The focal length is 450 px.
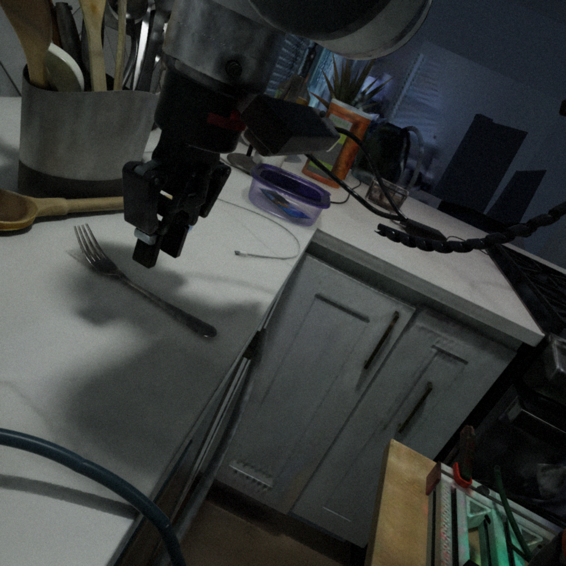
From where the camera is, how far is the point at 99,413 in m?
0.319

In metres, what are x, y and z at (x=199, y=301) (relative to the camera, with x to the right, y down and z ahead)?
(-0.094, 0.021, 0.498)

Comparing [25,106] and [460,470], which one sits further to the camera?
[460,470]

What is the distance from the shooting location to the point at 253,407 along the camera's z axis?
1125mm

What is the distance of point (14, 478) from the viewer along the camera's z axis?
257mm

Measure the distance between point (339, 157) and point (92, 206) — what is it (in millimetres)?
872

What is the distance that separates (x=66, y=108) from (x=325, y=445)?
93.5cm

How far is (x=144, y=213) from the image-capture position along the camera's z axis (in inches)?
14.43

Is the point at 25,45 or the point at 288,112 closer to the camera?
the point at 288,112

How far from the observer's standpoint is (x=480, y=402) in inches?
40.62

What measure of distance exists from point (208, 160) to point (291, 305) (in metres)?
0.616

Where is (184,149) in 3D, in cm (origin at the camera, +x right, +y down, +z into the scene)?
(-8.1, -11.0, 36.8)

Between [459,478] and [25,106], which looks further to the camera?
[459,478]

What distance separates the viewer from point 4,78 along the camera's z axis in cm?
82.4

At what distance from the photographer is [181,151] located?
1.198 ft

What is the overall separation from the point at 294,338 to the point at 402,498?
46.0 cm

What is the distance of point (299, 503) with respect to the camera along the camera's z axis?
1.231 meters
